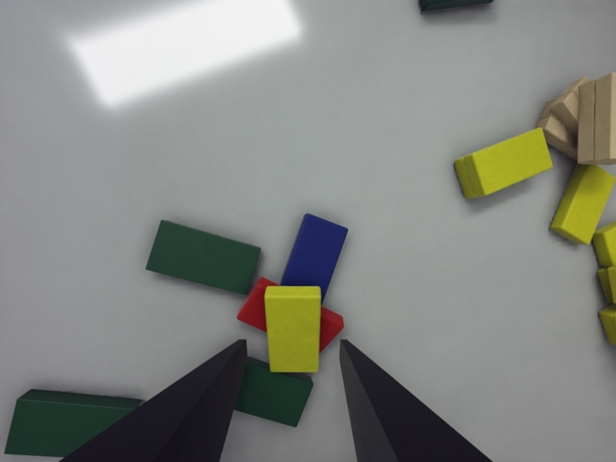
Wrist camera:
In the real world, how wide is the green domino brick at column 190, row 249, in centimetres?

2 cm.

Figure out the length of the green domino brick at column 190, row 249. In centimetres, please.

4 cm.

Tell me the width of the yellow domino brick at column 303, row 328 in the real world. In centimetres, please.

2 cm.

